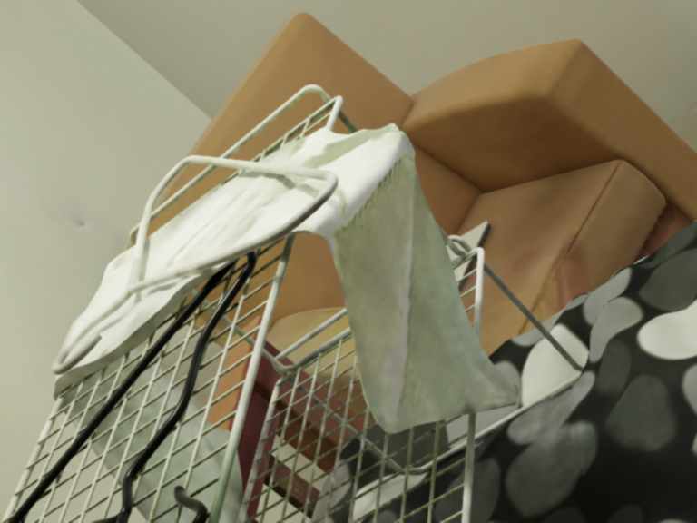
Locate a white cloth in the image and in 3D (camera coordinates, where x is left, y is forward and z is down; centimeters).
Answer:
(417, 340), at (-4.7, 97.6, 5.4)

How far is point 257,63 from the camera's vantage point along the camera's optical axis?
263.7 cm

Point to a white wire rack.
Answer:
(482,265)

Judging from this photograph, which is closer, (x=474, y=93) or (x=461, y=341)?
(x=461, y=341)

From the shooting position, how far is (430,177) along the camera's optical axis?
2.66m

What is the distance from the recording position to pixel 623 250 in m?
2.30

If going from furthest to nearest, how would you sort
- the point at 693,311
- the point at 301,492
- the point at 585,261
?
the point at 585,261, the point at 301,492, the point at 693,311

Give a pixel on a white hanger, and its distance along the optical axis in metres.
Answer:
(309,211), 0.875 metres

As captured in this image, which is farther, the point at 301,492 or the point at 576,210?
the point at 576,210

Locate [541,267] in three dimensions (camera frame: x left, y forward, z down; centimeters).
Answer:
(-31.2, 228.9, 1.0)

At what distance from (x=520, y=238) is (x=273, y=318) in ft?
1.50

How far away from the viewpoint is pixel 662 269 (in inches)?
49.71

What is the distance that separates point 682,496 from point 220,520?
1.193 ft

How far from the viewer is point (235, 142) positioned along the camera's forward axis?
99.99 inches

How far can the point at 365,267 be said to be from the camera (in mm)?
947

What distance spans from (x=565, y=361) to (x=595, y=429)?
0.18 meters

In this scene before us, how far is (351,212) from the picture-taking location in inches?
37.02

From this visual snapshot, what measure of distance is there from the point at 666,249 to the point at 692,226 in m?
0.03

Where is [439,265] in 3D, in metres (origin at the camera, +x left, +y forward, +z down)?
(-0.065, 1.011, 0.003)

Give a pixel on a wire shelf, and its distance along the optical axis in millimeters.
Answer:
(255, 353), 848 millimeters

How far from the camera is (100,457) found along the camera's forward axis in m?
0.92

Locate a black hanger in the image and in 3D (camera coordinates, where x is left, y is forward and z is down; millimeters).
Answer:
(141,460), at (124, 844, 119)
